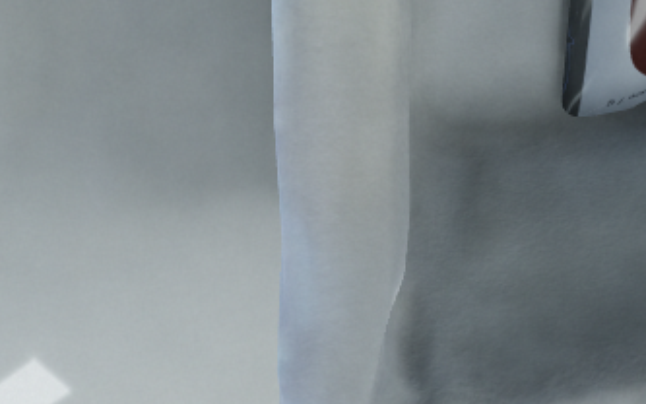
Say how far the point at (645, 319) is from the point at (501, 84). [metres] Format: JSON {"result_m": 0.067}
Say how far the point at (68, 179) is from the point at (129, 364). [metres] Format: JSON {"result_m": 0.058}
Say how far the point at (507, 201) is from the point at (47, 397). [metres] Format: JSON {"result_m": 0.133}
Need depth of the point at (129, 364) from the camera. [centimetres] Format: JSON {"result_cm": 31.0}
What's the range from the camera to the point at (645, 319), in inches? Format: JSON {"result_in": 9.5}
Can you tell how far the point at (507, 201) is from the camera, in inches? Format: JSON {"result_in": 10.5}
